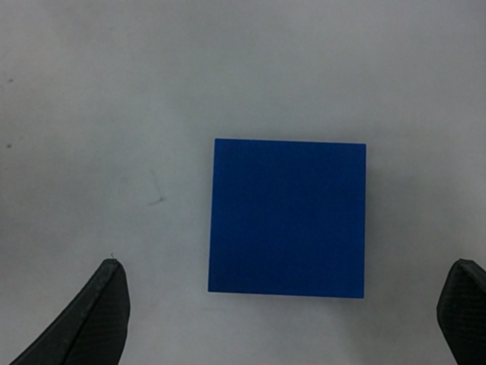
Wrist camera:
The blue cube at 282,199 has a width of 5 cm.
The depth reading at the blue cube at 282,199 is 15 cm.
